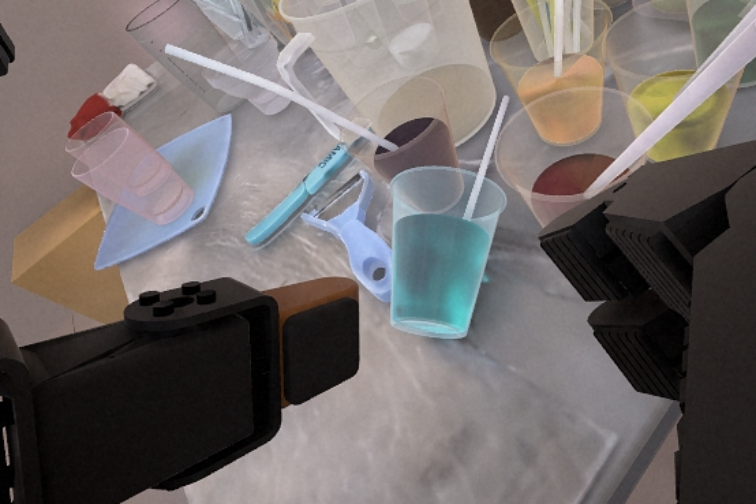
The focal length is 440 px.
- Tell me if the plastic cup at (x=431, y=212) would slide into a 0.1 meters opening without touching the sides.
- yes
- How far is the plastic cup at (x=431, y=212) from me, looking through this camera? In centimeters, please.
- Approximately 24 centimeters.
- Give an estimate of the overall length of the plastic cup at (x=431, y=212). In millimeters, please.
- Somewhere around 99 millimeters.
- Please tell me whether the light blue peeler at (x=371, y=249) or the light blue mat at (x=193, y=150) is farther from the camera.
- The light blue mat is more distant.
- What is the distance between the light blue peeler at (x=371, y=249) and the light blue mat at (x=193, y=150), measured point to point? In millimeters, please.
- Estimated: 357 millimeters.
